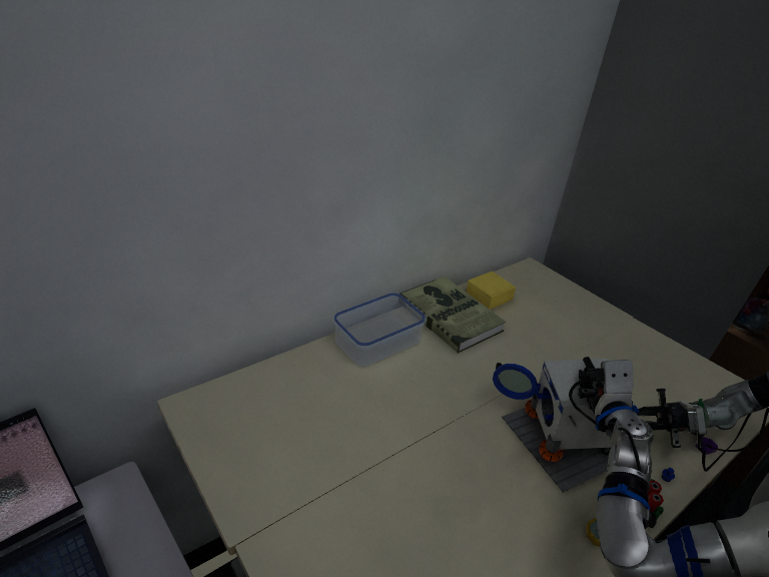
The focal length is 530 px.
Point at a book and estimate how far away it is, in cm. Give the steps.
Pixel: (460, 316)
Opposite edges: (415, 287), (485, 340)
Apparent size = √((485 - 415)² + (340 - 287)²) = 88 px
True size ≈ 24.8 cm
Distance = focal length · true size / apparent size = 530 · 24.8 / 88 = 149.4 cm
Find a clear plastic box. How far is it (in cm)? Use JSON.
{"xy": [369, 358], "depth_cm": 125.0}
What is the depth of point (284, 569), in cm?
86.4
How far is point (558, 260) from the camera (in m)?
1.832
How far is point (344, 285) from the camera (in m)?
1.367
